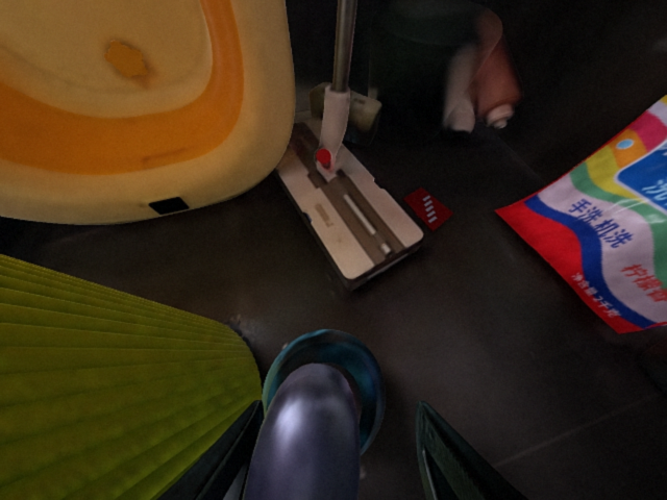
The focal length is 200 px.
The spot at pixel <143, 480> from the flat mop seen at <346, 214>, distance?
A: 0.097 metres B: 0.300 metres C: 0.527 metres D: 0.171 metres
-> B
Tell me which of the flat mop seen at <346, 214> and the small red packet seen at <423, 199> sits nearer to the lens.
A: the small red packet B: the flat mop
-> B
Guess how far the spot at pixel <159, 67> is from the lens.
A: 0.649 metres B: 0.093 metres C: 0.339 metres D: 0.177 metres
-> C
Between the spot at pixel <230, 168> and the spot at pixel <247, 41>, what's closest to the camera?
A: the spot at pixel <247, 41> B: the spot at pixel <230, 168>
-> A
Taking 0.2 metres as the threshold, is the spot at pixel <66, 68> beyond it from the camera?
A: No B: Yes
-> B
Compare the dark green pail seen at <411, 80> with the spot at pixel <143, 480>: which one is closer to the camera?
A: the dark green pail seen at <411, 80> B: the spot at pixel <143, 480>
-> B
